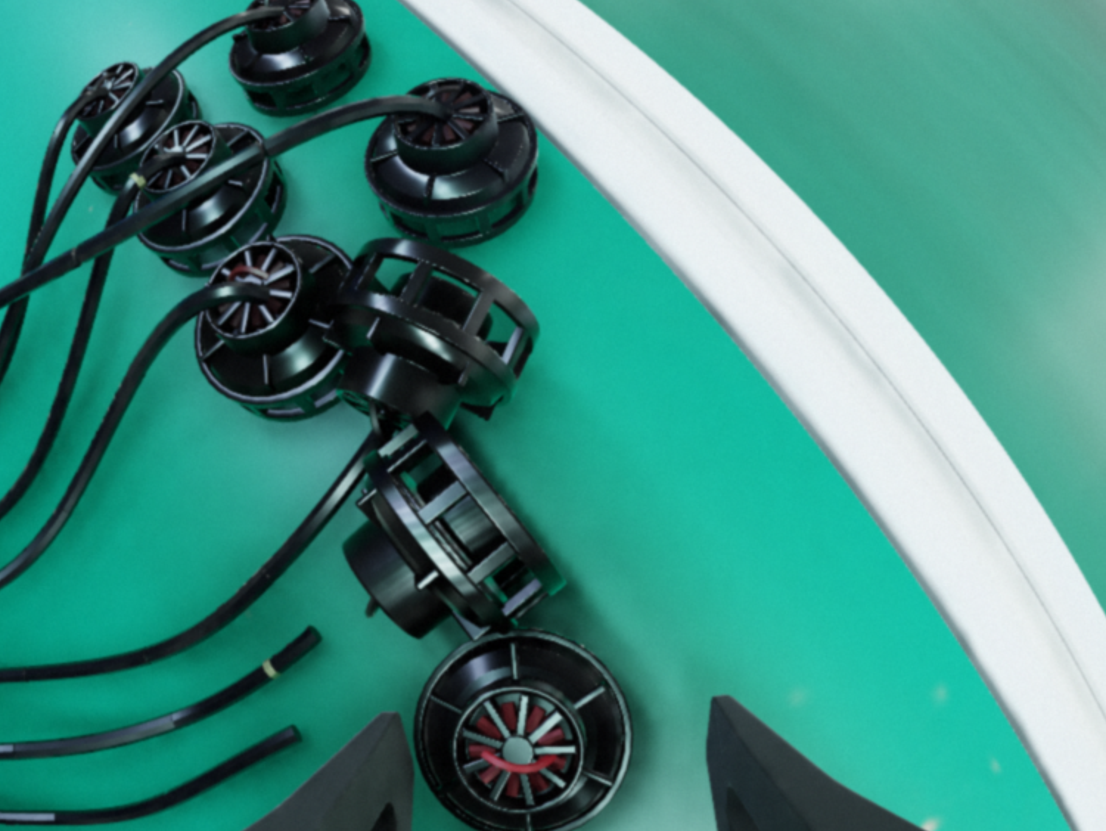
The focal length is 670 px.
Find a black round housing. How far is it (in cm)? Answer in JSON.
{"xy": [522, 747], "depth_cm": 10.0}
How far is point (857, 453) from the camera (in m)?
0.137
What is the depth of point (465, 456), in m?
0.098
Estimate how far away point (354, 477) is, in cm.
11.7
